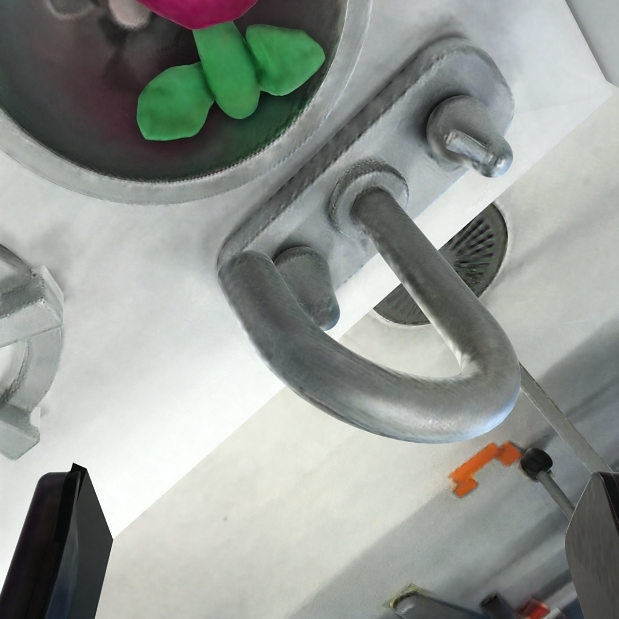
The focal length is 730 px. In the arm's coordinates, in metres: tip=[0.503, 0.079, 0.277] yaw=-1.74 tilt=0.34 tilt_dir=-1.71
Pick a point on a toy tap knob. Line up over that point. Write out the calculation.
Toy tap knob: pixel (475, 130)
Spot straight below the gripper: (122, 18)
Gap right in the image ≈ 0.124 m
Gap up in the image ≈ -0.030 m
Image right, in the arm's axes = (cos(yaw), sin(yaw)) = (cos(-1.74), sin(-1.74)) = (-0.168, -0.986)
Image up, in the arm's axes = (-sin(yaw), cos(yaw)) = (0.986, -0.168)
Move = gap right × image right + gap up × image up = 0.124 × (-0.168, -0.986) + (-0.030) × (0.986, -0.168) = (-0.050, -0.117) m
Goal = tip + move = (0.503, 0.079) + (-0.050, -0.117) = (0.453, -0.038) m
Length of the move = √((-0.050)² + (-0.117)²) = 0.127 m
Lined up already (within 0.02 m)? 0.127 ≥ 0.02, so no
